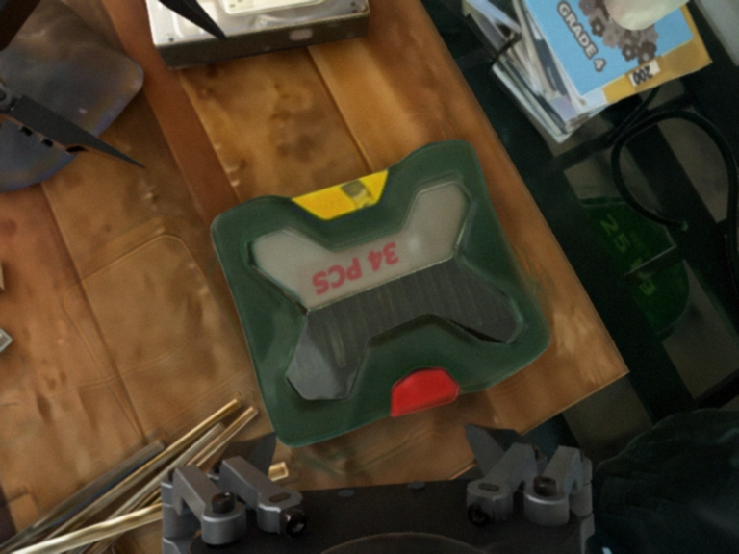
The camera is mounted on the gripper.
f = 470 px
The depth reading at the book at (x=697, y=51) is 77 centimeters.
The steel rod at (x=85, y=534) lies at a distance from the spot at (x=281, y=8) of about 35 centimeters.
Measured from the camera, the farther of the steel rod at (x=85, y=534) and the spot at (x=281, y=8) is the spot at (x=281, y=8).
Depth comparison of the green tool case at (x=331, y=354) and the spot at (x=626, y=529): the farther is the spot at (x=626, y=529).
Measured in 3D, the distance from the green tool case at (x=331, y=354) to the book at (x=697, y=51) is 85 centimeters.
